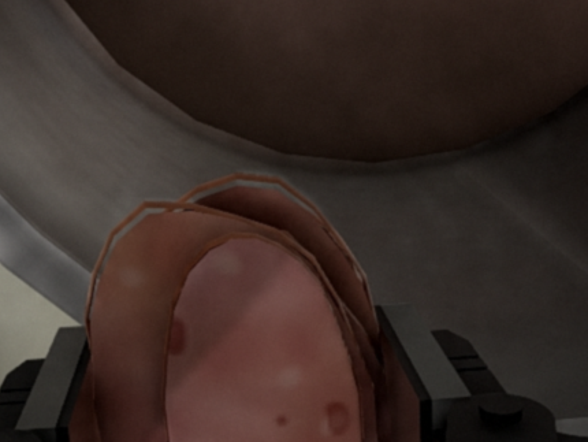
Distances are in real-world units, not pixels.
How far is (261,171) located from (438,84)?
0.092 meters

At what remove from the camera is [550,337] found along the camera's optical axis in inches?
11.14

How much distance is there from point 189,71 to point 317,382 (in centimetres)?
31.0

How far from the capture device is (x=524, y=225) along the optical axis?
368mm

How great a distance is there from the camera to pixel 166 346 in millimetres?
132

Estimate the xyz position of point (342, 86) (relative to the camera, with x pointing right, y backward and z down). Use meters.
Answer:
(0.022, -0.436, -0.061)

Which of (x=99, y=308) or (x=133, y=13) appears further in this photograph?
(x=133, y=13)

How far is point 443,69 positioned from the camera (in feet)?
1.440

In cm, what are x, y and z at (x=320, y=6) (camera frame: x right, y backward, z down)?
(1.2, -42.2, -9.5)

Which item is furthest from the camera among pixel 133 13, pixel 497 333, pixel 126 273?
pixel 133 13

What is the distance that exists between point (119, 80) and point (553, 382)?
0.254 meters

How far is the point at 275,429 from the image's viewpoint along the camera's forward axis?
0.136 meters

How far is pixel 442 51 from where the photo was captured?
1.428ft

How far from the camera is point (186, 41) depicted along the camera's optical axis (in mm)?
422

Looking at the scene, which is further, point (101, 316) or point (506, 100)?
point (506, 100)

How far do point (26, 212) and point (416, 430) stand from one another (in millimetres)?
118

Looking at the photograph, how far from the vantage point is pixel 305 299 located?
131mm

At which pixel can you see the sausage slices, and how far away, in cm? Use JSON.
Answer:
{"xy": [224, 438], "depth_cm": 13.5}
